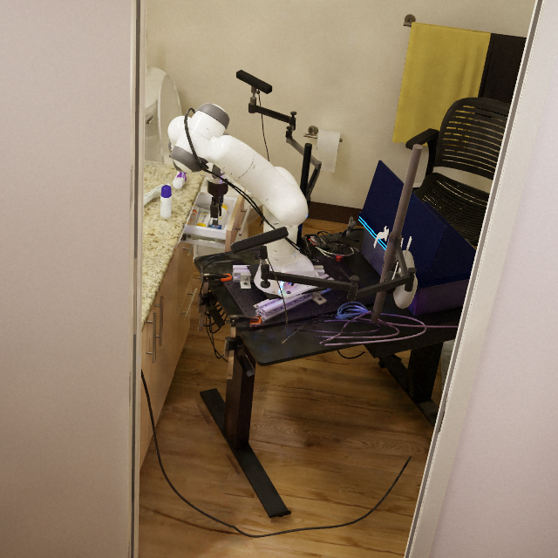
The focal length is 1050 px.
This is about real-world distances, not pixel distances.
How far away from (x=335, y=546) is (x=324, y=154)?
6.679 ft

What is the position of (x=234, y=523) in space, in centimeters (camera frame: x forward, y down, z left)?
(362.8, 84.5, 15.5)

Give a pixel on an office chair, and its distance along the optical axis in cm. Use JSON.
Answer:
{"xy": [460, 209], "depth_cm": 461.6}

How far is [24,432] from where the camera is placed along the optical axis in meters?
2.861

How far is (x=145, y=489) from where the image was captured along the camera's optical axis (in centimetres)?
371.9

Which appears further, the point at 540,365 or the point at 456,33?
the point at 456,33

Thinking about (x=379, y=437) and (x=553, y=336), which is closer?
(x=553, y=336)

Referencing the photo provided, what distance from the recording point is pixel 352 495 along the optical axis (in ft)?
12.410

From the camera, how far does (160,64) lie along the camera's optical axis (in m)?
4.949

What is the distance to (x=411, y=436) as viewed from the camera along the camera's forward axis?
406.2cm

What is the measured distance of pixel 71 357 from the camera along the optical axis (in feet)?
8.877

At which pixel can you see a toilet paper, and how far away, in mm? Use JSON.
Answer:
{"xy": [323, 148], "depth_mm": 4945}

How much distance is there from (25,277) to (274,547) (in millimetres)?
1479

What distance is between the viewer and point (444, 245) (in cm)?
360.7

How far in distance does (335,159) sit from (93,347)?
251.1 centimetres

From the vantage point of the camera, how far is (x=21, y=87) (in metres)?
2.270

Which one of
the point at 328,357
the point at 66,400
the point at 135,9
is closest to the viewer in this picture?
the point at 135,9

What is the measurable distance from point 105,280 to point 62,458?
632mm

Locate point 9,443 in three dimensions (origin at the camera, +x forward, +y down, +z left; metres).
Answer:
(2.884, 0.451, 0.741)
